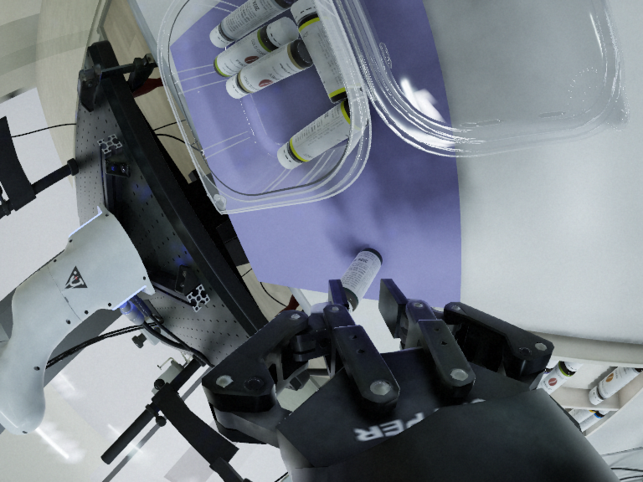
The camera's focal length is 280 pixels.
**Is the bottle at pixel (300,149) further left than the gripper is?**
Yes

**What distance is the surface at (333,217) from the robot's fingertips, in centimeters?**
Around 9.6 centimeters

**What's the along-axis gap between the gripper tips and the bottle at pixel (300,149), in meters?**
Around 0.052 meters

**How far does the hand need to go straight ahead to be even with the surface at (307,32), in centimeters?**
Around 1.5 centimeters

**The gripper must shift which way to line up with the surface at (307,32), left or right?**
Left

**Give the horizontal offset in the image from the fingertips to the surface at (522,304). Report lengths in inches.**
6.0 inches to the right

